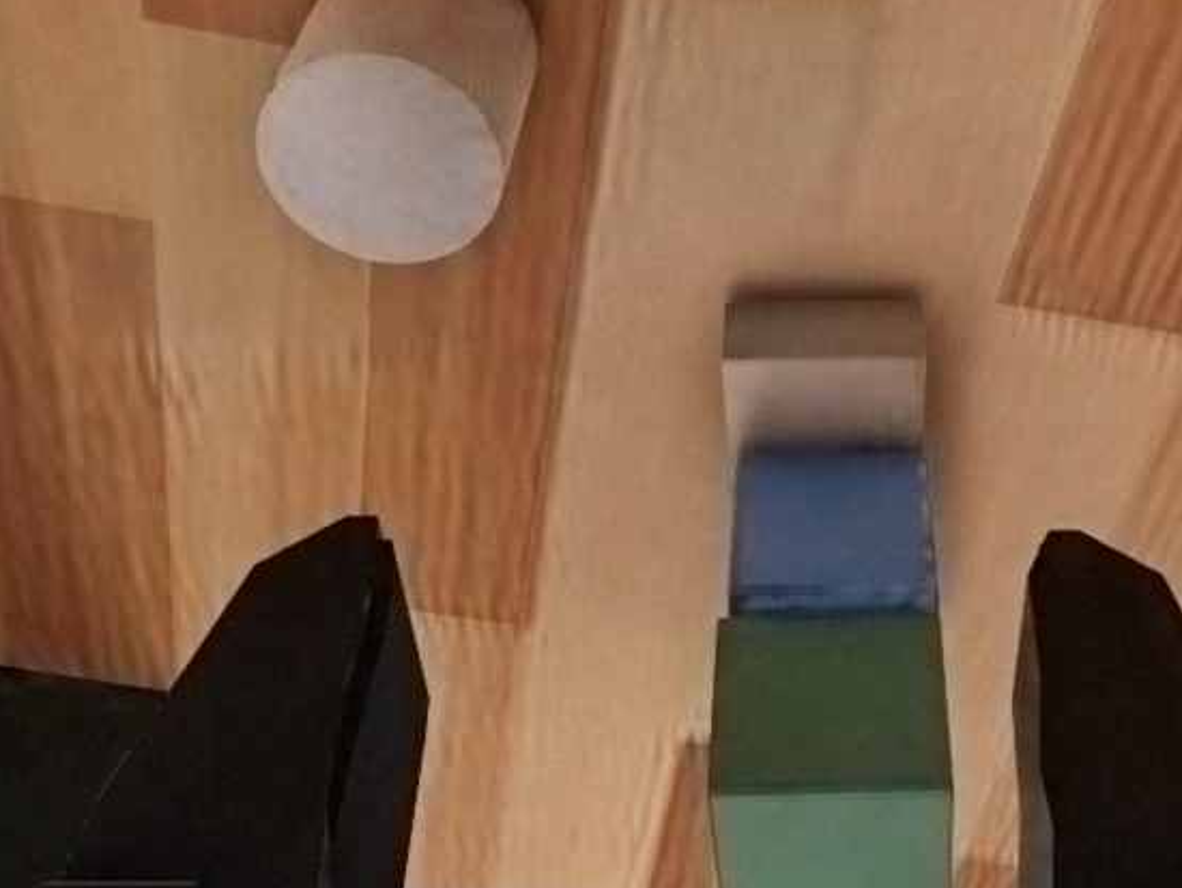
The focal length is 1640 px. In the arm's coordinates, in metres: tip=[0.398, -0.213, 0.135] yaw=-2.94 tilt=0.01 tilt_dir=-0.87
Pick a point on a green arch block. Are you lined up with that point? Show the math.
Green arch block: pixel (865, 751)
Going straight down, the gripper lands at: (752, 71)
Offset right in the image ≈ 0.014 m
Offset up in the image ≈ -0.055 m
Image right, in the arm's axes = (cos(yaw), sin(yaw)) = (cos(-2.94), sin(-2.94)) = (-0.980, -0.200)
Image up, in the arm's axes = (-sin(yaw), cos(yaw)) = (0.200, -0.980)
Move = offset right × image right + offset up × image up = 0.014 × (-0.980, -0.200) + (-0.055) × (0.200, -0.980) = (-0.025, 0.051) m
Target = tip + move = (0.398, -0.213) + (-0.025, 0.051) = (0.373, -0.162) m
Length of the move = √((-0.025)² + 0.051²) = 0.057 m
Lined up (within 0.02 m)? 0.057 ≥ 0.02, so no
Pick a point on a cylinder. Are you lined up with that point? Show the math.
Cylinder: pixel (400, 127)
Going straight down, the gripper lands at: (752, 71)
Offset right in the image ≈ -0.039 m
Offset up in the image ≈ 0.009 m, after correcting for the viewing angle (in raw pixels, the point is below the landing spot)
Image right, in the arm's axes = (cos(yaw), sin(yaw)) = (cos(-2.94), sin(-2.94)) = (-0.980, -0.200)
Image up, in the arm's axes = (-sin(yaw), cos(yaw)) = (0.200, -0.980)
Move = offset right × image right + offset up × image up = -0.039 × (-0.980, -0.200) + 0.009 × (0.200, -0.980) = (0.040, -0.001) m
Target = tip + move = (0.398, -0.213) + (0.040, -0.001) = (0.438, -0.214) m
Length of the move = √(0.040² + (-0.001)²) = 0.040 m
Lined up (within 0.02 m)? 0.040 ≥ 0.02, so no
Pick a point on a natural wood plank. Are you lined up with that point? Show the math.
Natural wood plank: pixel (798, 398)
Going straight down, the gripper lands at: (752, 71)
Offset right in the image ≈ 0.006 m
Offset up in the image ≈ -0.043 m
Image right, in the arm's axes = (cos(yaw), sin(yaw)) = (cos(-2.94), sin(-2.94)) = (-0.980, -0.200)
Image up, in the arm's axes = (-sin(yaw), cos(yaw)) = (0.200, -0.980)
Move = offset right × image right + offset up × image up = 0.006 × (-0.980, -0.200) + (-0.043) × (0.200, -0.980) = (-0.014, 0.041) m
Target = tip + move = (0.398, -0.213) + (-0.014, 0.041) = (0.384, -0.172) m
Length of the move = √((-0.014)² + 0.041²) = 0.043 m
Lined up (within 0.02 m)? 0.043 ≥ 0.02, so no
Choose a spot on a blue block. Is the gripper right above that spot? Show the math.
Blue block: pixel (791, 536)
Going straight down, the gripper lands at: (752, 71)
Offset right in the image ≈ 0.006 m
Offset up in the image ≈ -0.052 m
Image right, in the arm's axes = (cos(yaw), sin(yaw)) = (cos(-2.94), sin(-2.94)) = (-0.980, -0.200)
Image up, in the arm's axes = (-sin(yaw), cos(yaw)) = (0.200, -0.980)
Move = offset right × image right + offset up × image up = 0.006 × (-0.980, -0.200) + (-0.052) × (0.200, -0.980) = (-0.016, 0.050) m
Target = tip + move = (0.398, -0.213) + (-0.016, 0.050) = (0.382, -0.163) m
Length of the move = √((-0.016)² + 0.050²) = 0.052 m
Lined up (within 0.02 m)? 0.052 ≥ 0.02, so no
